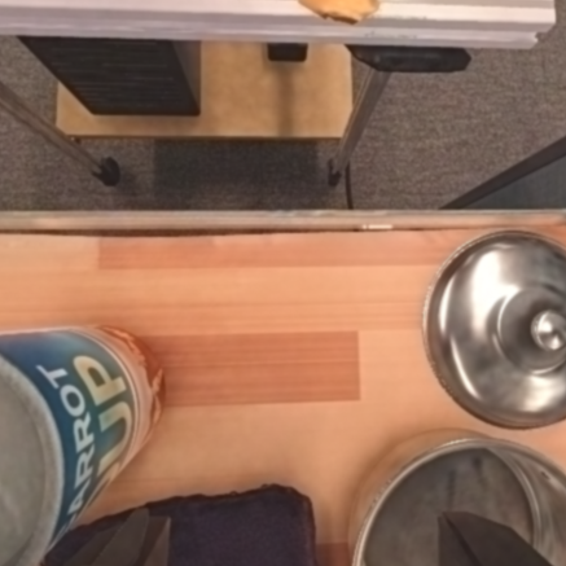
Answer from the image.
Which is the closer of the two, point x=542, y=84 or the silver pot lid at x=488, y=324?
silver pot lid at x=488, y=324
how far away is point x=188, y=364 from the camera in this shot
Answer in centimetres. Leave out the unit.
16.0
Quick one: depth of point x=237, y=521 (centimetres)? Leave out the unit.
14.6
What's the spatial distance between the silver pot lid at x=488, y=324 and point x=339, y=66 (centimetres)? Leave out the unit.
52.4
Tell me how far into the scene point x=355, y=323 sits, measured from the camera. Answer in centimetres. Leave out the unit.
16.1
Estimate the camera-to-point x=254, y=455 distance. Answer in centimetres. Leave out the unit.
15.8
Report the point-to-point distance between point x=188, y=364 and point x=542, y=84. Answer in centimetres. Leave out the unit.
93.2
